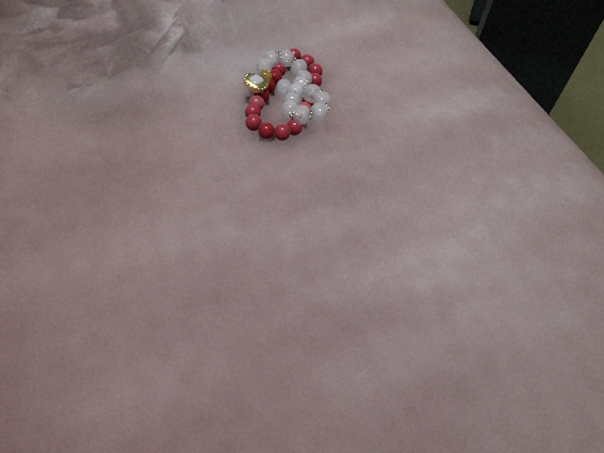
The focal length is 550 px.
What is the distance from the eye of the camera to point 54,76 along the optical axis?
0.354m

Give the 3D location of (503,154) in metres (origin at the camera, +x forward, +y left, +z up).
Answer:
(0.337, -0.121, 0.044)

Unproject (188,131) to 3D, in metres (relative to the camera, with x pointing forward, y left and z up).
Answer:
(0.336, 0.071, 0.059)

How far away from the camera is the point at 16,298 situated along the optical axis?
0.859 ft

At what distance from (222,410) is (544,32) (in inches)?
22.81

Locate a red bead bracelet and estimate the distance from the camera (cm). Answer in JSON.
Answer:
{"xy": [266, 127], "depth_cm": 32.8}

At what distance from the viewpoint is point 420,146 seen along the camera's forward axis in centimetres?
33.7

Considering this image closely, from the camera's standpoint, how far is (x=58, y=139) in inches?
12.63

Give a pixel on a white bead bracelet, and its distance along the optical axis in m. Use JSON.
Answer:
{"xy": [322, 105], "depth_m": 0.327}

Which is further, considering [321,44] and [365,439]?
[321,44]

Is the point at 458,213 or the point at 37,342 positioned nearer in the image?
the point at 37,342

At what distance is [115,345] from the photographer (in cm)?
25.3

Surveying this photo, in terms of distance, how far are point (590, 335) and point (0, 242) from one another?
29.8cm

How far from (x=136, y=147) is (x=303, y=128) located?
103 mm

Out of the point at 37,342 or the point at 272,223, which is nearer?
the point at 37,342

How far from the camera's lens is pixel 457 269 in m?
0.288

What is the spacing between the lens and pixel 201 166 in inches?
12.58

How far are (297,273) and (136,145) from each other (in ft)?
0.428

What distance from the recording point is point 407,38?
39.9 cm
